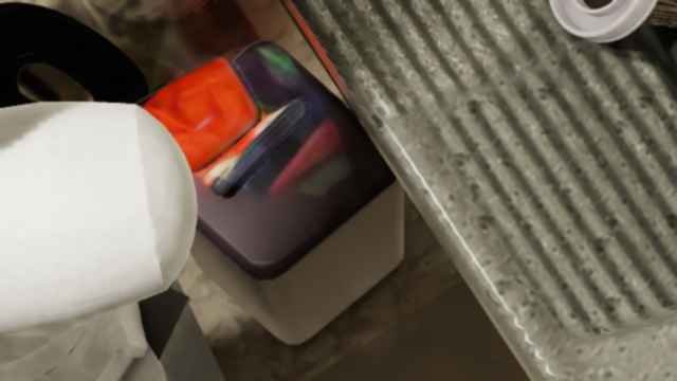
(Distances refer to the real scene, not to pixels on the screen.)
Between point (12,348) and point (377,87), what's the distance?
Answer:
~0.38 m
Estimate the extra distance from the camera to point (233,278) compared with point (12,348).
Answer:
The gap is 0.95 m.
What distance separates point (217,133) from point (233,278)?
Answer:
0.24 m
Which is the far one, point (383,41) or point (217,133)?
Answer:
Point (217,133), by depth.
